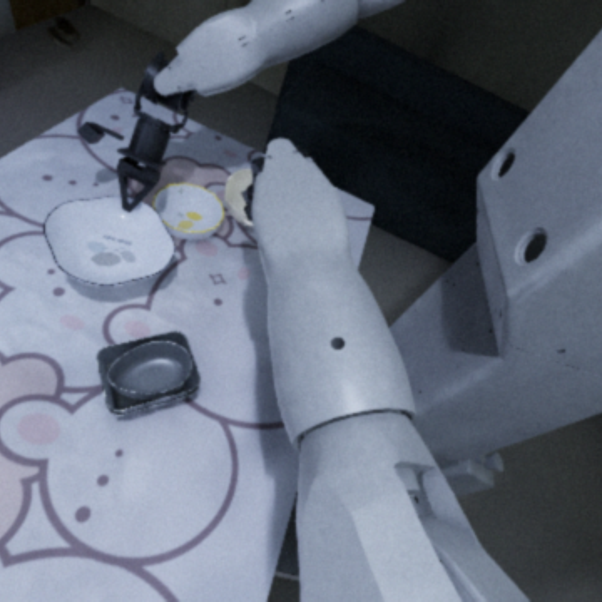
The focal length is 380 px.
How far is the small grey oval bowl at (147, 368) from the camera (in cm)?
54.2
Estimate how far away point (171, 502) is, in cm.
52.6
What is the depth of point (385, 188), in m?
2.00
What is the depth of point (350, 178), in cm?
202.6
